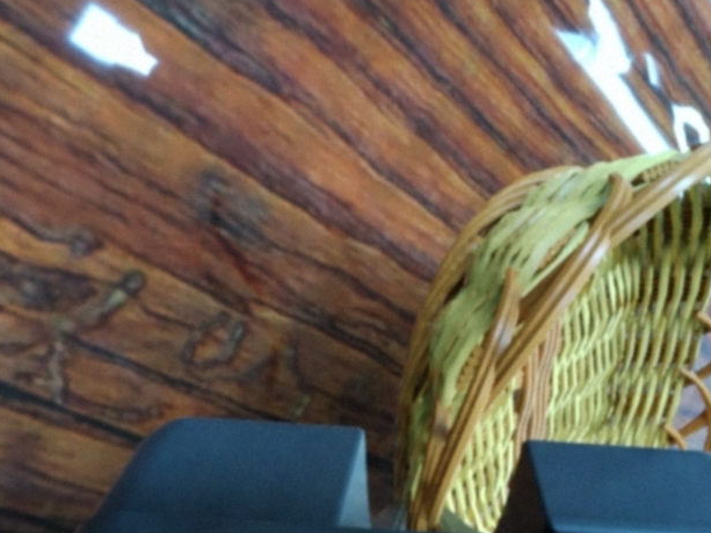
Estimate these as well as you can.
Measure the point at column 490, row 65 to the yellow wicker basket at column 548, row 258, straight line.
13.8 centimeters
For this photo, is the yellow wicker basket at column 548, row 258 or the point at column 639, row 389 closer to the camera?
the yellow wicker basket at column 548, row 258
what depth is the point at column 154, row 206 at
18.9 centimeters
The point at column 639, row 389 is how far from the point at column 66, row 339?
20.7 centimeters
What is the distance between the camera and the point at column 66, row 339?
19.3 centimeters
